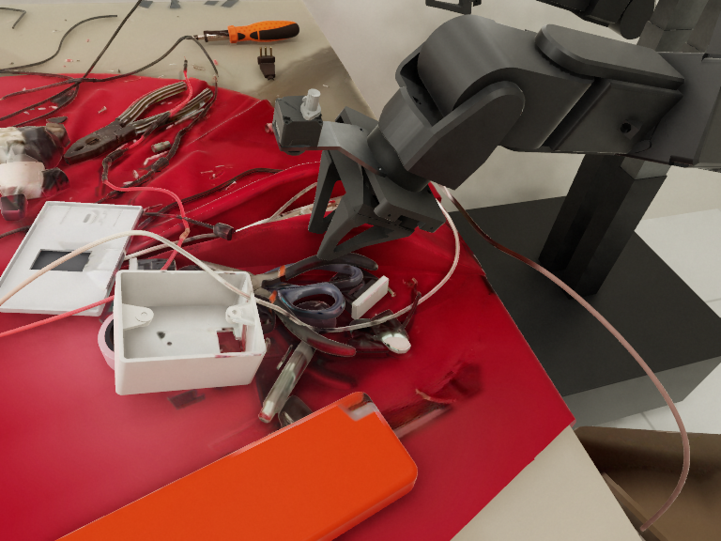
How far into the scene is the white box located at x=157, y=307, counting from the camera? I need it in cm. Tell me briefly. Roughly 41.1 centimeters from the viewpoint.
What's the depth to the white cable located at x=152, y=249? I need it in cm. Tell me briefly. Close to 46.4 centimeters.
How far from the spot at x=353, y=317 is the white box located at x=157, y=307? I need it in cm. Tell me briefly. My estimate is 16.2 centimeters.
